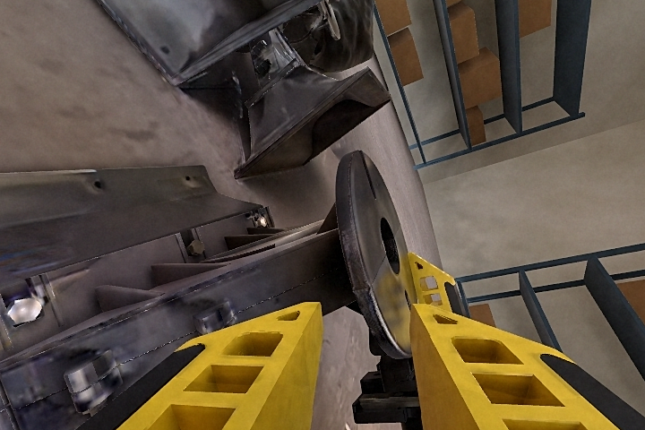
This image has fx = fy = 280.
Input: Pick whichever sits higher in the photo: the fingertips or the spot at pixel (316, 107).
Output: the spot at pixel (316, 107)
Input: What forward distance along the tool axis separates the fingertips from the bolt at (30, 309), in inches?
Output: approximately 0.7 in
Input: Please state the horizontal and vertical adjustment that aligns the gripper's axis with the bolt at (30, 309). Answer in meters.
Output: 0.147 m to the left and 0.024 m down
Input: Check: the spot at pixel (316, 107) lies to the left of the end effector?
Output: yep
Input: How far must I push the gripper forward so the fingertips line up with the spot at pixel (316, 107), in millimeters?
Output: approximately 296 mm
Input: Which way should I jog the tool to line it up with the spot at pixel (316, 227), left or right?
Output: left
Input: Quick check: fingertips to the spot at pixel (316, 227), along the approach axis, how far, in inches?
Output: approximately 3.0 in
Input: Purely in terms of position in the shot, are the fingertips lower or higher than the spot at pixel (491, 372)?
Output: higher
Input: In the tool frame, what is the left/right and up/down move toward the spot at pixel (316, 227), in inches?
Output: 1.1 in to the left and 0.4 in down
